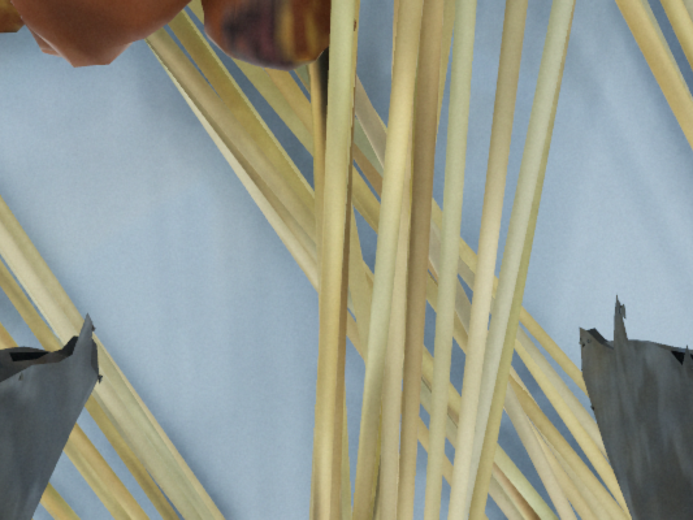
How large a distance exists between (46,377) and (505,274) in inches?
2.85

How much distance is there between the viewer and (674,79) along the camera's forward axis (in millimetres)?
147

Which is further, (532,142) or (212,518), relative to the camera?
(212,518)

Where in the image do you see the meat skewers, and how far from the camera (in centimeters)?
(393, 332), 14.1 centimeters

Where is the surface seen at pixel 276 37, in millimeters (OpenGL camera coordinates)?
(-9, 28, -124)

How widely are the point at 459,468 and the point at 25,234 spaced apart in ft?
0.290

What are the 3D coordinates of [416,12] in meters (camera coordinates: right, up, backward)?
(0.008, 0.029, -0.113)

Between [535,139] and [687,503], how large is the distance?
6.5 centimetres

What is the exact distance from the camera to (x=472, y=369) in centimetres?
15.0

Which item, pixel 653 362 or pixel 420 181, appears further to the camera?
pixel 420 181

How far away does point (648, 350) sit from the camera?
9.4 centimetres

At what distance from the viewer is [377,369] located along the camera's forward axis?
0.141 m

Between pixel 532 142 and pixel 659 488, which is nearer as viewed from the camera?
pixel 659 488

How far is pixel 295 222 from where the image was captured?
0.163m

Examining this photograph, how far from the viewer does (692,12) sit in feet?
0.496

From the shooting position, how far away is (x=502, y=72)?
126mm

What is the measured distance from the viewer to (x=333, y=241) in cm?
13.3

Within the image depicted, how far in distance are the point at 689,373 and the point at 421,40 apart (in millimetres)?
57
